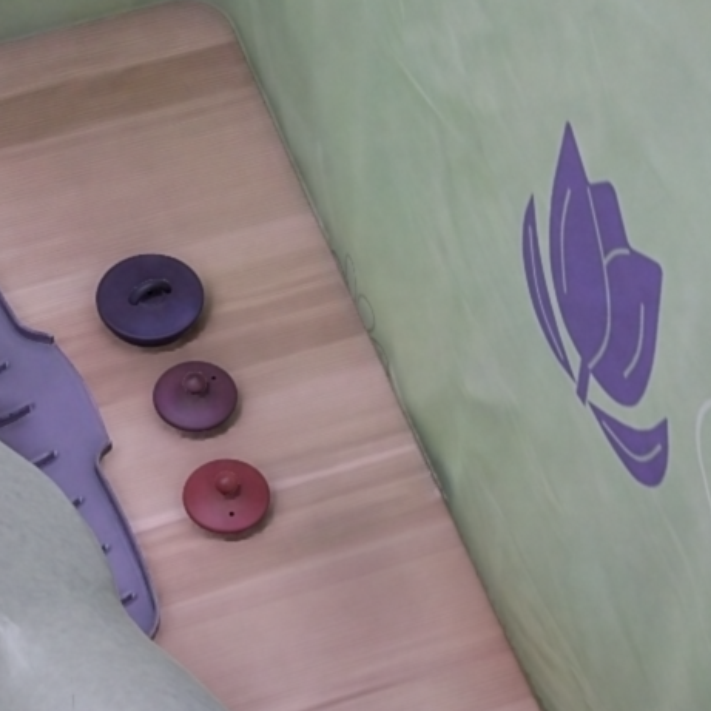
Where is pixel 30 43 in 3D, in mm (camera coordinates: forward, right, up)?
(1492, -195, 187)

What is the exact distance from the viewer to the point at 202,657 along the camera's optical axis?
125.4 centimetres

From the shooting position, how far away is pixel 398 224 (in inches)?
49.83

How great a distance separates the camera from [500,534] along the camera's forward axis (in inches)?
48.70

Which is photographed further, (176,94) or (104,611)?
(176,94)

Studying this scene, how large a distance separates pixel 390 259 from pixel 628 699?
285mm

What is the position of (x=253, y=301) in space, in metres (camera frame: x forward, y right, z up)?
(1.385, -0.057, 0.030)

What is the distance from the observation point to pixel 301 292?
1.390 metres

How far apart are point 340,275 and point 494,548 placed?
21.7 centimetres

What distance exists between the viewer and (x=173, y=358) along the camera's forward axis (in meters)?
1.361

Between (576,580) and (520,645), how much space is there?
4.64 inches

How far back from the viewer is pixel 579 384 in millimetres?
1064

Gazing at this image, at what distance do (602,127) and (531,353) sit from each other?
0.181m

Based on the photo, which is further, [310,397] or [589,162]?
[310,397]

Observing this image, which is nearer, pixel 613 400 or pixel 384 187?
pixel 613 400

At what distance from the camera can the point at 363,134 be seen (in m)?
1.273

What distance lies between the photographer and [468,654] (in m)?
1.260
